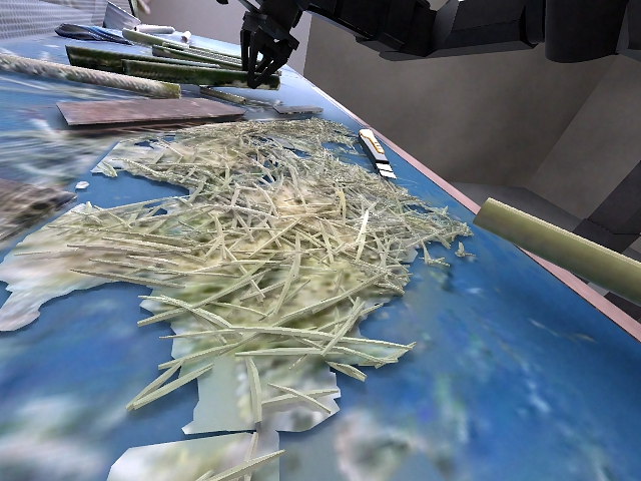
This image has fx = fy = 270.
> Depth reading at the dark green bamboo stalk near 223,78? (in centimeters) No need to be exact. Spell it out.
Forty-six centimetres.
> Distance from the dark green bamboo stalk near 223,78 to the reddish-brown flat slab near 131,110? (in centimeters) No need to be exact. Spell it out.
Twenty-two centimetres.
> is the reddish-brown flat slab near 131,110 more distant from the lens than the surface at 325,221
Yes.
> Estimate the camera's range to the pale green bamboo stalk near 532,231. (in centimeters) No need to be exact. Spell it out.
Seventeen centimetres.
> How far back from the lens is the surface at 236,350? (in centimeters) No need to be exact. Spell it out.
Eleven centimetres.
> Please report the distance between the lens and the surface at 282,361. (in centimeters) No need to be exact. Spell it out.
Twelve centimetres.
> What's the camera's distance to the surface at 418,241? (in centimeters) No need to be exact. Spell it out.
Twenty-one centimetres.
